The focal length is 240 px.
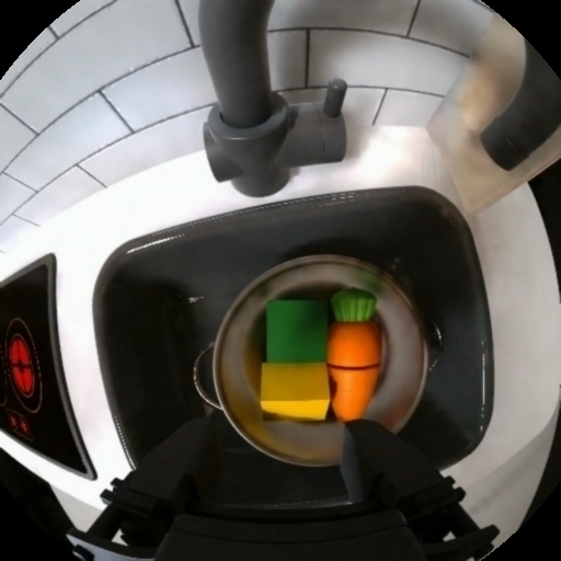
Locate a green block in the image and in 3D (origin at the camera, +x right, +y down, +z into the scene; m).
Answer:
(298, 318), at (0.011, 0.022, 0.139)

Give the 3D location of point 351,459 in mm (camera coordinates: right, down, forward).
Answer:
(24, 60, 62)

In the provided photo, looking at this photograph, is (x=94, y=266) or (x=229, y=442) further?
(x=229, y=442)

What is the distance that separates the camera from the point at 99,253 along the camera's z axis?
0.416 feet

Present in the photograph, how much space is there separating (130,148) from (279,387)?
170 mm

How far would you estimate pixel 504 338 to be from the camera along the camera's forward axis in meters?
0.10

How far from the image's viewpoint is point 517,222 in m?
0.11

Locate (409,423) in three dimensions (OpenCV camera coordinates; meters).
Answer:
(0.100, 0.111, 0.143)

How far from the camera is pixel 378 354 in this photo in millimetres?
131

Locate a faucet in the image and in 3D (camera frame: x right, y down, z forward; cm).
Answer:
[255, 169], at (-1.1, -4.9, 9.7)

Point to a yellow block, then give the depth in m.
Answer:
[307,401], 0.122 m

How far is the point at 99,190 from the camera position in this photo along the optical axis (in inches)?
5.26

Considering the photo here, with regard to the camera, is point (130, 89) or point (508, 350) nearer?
point (130, 89)

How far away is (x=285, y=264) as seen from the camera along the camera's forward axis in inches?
4.84

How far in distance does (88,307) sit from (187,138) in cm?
12.7

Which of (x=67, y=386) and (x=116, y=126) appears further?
(x=67, y=386)

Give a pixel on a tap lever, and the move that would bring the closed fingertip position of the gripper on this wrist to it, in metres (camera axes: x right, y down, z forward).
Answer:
(330, 119), offset (0.021, -0.134, 0.008)

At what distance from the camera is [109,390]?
107 mm

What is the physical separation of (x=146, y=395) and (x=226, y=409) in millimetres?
65

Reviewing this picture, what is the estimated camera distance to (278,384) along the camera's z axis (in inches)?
5.08

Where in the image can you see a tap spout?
(242, 75)

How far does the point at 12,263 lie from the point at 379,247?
0.36 metres
